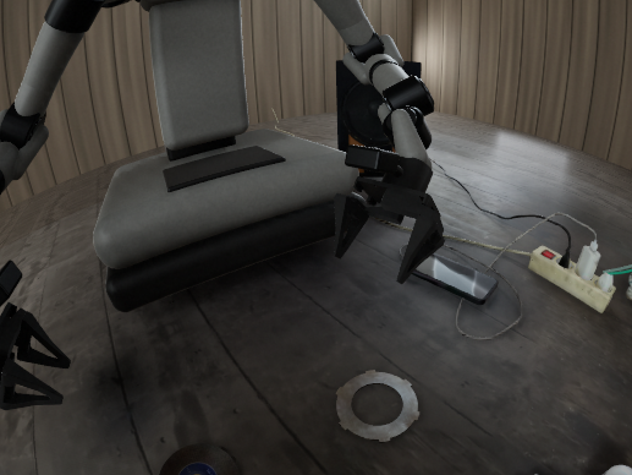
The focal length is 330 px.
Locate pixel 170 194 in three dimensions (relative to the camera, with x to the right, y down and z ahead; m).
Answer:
(-0.220, -0.070, 0.462)

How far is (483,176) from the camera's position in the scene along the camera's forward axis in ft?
3.446

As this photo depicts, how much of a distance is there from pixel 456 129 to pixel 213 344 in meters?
2.034

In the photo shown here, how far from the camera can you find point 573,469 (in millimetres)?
209

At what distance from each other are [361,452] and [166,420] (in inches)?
9.55

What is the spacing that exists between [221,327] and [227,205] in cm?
18.7

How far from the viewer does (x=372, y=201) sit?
443 millimetres

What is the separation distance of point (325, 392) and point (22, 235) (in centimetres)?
148.2

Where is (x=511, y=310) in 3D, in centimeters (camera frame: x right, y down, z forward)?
(31.6, 11.2, 45.4)

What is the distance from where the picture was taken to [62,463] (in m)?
0.265

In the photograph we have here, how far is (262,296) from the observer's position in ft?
1.783

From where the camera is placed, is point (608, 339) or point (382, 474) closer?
point (382, 474)

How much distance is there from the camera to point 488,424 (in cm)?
29.1

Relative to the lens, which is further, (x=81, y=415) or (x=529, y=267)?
(x=529, y=267)

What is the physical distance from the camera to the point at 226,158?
0.578m

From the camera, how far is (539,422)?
0.274 metres

